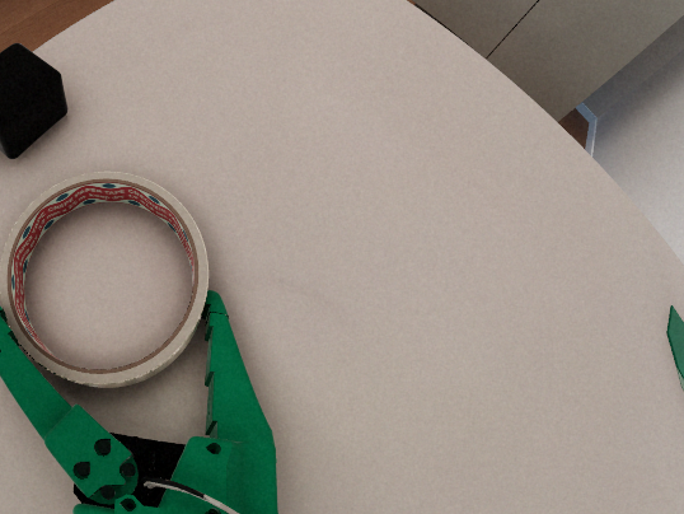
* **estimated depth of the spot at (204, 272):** 16.3 cm
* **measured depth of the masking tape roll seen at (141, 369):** 14.0 cm
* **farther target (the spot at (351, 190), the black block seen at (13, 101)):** The spot at (351, 190)
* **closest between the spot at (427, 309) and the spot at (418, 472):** The spot at (418, 472)
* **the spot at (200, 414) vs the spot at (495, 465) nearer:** The spot at (200, 414)
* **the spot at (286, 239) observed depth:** 20.4 cm
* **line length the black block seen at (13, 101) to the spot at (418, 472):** 26.3 cm
